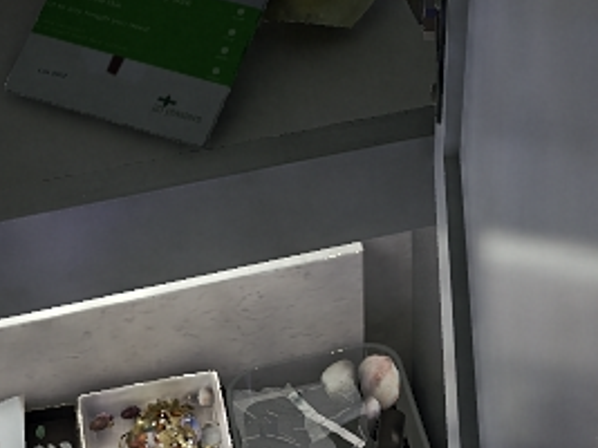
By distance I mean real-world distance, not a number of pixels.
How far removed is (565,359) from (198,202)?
0.350m

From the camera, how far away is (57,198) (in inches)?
21.72

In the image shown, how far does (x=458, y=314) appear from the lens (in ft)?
1.472

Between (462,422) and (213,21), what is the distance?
0.782 feet

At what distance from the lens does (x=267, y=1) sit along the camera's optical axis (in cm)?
58.3

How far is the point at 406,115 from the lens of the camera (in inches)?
22.75

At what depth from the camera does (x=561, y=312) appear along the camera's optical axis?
0.230 meters

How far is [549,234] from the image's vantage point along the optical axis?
244mm

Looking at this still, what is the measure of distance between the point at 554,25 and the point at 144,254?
36.1cm

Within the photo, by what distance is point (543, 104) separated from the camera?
252 mm

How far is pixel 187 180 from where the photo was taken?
55.6 cm

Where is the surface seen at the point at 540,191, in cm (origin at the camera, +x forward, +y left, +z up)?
(25.7, -4.7, 0.6)

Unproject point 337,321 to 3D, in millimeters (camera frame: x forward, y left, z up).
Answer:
(1098, -31, -79)

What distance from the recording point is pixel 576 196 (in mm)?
211

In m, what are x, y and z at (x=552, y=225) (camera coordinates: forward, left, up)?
(0.241, -0.046, 0.000)
